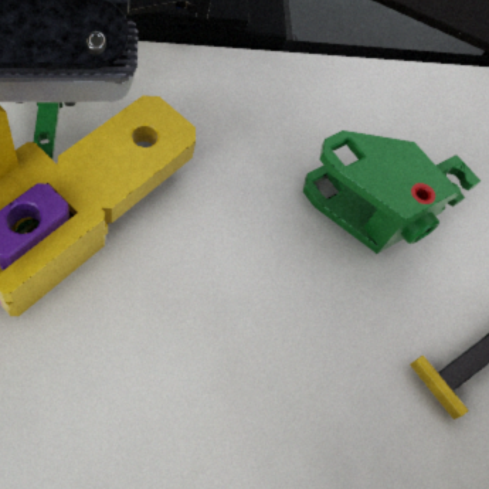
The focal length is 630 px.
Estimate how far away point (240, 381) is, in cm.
32.3
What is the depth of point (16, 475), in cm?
29.3
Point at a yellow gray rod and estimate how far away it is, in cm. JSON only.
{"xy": [448, 379], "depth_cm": 32.1}
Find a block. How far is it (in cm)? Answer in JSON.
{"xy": [51, 204], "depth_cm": 32.1}
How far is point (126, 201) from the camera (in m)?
0.343
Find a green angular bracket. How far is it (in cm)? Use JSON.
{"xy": [394, 199], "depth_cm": 33.6}
